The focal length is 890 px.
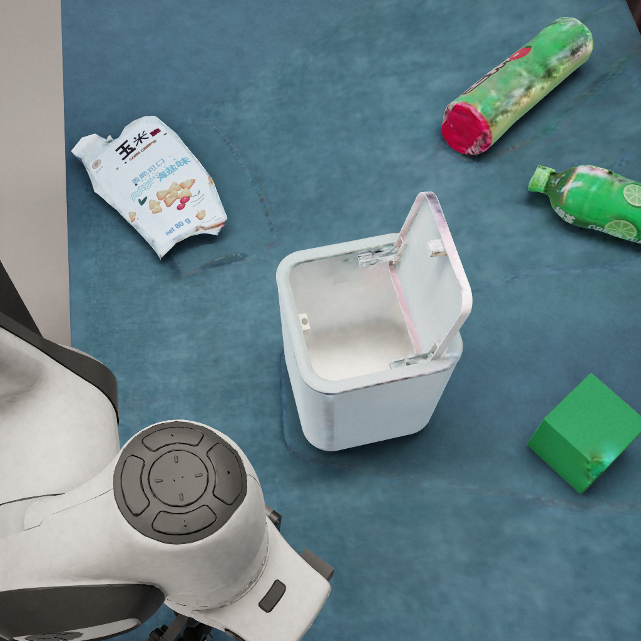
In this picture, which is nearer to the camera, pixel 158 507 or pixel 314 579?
pixel 158 507

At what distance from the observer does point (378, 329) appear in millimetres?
935

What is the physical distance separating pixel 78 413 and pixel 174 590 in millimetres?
120

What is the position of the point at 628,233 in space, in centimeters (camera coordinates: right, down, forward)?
(33.6, -9.5, 96.9)

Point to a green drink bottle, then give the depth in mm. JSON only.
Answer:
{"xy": [618, 216], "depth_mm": 957}

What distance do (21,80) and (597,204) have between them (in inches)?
59.47

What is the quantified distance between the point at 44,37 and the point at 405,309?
162.1cm

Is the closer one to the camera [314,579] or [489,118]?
[314,579]

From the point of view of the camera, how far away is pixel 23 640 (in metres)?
0.510

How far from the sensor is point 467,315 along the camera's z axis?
684mm

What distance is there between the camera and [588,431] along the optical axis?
815mm

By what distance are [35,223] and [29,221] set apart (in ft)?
0.047

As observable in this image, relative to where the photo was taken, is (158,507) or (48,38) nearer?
(158,507)

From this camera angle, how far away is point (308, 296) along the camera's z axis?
85.8cm

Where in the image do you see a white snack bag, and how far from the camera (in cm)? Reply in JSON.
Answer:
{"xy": [171, 191], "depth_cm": 97.7}

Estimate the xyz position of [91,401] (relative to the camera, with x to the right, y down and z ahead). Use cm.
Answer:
(-14.1, 5.0, 54.7)

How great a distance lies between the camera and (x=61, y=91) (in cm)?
201.2

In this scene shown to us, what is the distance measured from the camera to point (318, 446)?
2.826ft

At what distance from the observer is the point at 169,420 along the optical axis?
1.624 feet
